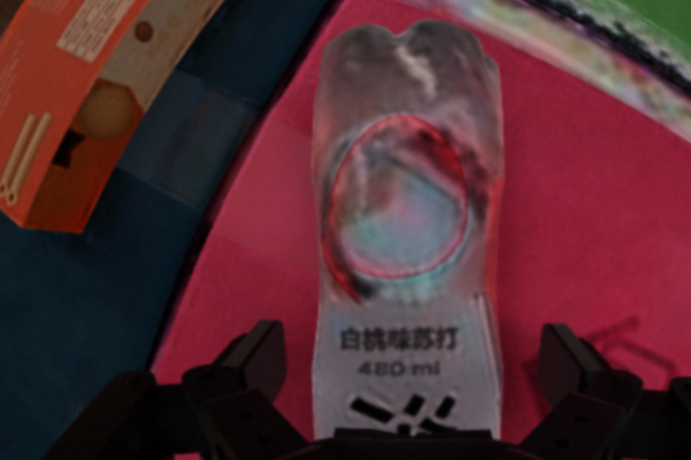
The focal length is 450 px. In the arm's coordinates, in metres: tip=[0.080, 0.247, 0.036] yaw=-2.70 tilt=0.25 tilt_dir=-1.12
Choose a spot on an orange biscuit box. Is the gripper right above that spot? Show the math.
Orange biscuit box: pixel (51, 100)
Where the gripper would land: (412, 331)
Gap right in the image ≈ -0.152 m
Gap up in the image ≈ 0.093 m
Image right, in the arm's axes = (cos(yaw), sin(yaw)) = (cos(-2.70), sin(-2.70)) = (-0.904, -0.427)
Image up, in the arm's axes = (-sin(yaw), cos(yaw)) = (0.427, -0.904)
Move = gap right * image right + gap up * image up = -0.152 * (-0.904, -0.427) + 0.093 * (0.427, -0.904) = (0.177, -0.019) m
New position = tip + move = (0.080, 0.247) + (0.177, -0.019) = (0.257, 0.228) m
Length of the move = sqrt(0.177^2 + (-0.019)^2) = 0.178 m
Lined up (within 0.02 m)? 0.178 >= 0.02, so no
